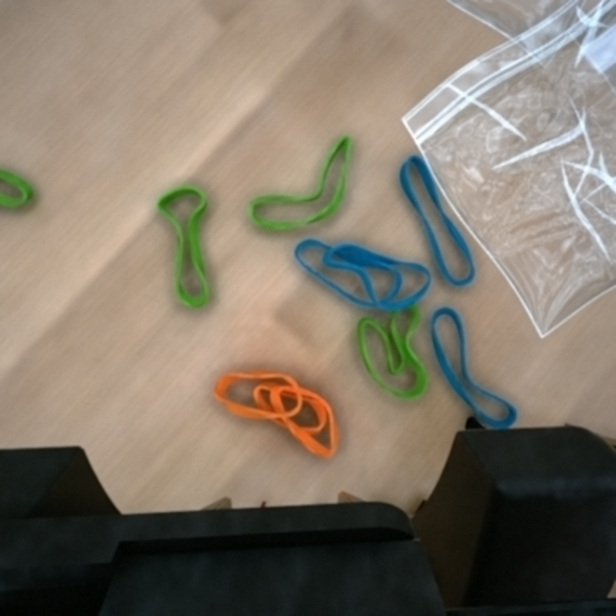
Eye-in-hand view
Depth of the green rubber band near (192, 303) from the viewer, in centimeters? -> Estimated at 20.6 cm.
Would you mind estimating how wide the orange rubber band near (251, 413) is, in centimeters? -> I'd put it at 2.5 cm.
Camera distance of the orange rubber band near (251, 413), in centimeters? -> Depth: 20.3 cm.
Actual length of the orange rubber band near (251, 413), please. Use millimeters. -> It's 47 mm long.
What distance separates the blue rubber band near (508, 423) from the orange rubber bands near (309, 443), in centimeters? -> 11.5 cm or so.
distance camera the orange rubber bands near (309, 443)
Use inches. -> Close to 8.0 in.
